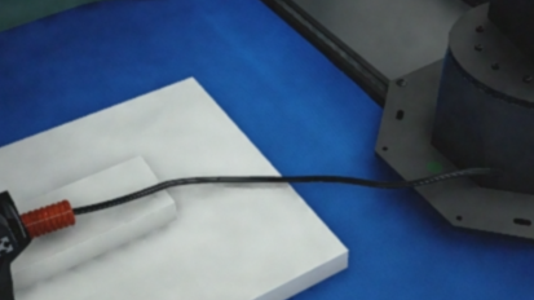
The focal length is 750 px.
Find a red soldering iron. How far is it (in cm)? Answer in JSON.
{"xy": [56, 215], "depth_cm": 45.6}
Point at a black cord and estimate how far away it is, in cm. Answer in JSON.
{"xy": [274, 180], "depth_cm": 51.5}
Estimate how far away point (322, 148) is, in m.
0.570
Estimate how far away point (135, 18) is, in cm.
70.6
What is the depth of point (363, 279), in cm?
47.9
